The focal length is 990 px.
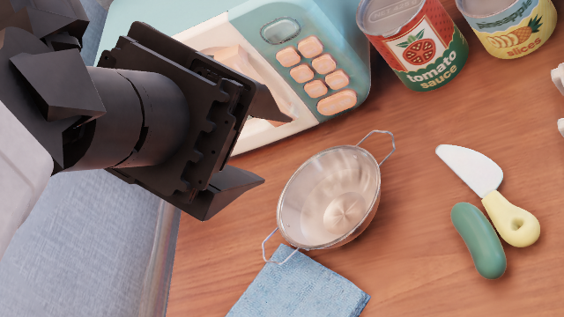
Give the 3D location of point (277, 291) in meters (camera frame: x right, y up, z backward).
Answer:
(-0.004, -0.108, -0.806)

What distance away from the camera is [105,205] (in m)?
0.930

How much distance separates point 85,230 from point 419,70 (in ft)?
1.101

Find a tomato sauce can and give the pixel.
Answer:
[448, 44]

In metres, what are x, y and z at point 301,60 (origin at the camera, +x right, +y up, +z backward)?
(0.017, 0.083, -0.833)

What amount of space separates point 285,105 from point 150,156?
11.93 inches

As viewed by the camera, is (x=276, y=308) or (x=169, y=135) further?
(x=276, y=308)

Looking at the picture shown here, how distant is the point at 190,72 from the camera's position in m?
0.597

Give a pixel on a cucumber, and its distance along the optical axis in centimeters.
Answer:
(478,240), 70.5 centimeters

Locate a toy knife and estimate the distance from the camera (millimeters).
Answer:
(468, 161), 775 millimeters

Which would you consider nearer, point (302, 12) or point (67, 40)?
point (67, 40)

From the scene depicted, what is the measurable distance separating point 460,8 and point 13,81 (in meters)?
0.454

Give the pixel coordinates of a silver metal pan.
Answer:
(346, 200)

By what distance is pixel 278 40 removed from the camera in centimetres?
81.3

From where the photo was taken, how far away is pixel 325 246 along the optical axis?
77.4cm

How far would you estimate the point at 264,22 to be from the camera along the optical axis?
2.628ft

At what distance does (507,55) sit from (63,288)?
1.419 ft

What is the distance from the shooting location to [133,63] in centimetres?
60.8

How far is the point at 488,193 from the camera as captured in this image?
2.447 feet

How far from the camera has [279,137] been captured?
35.91 inches
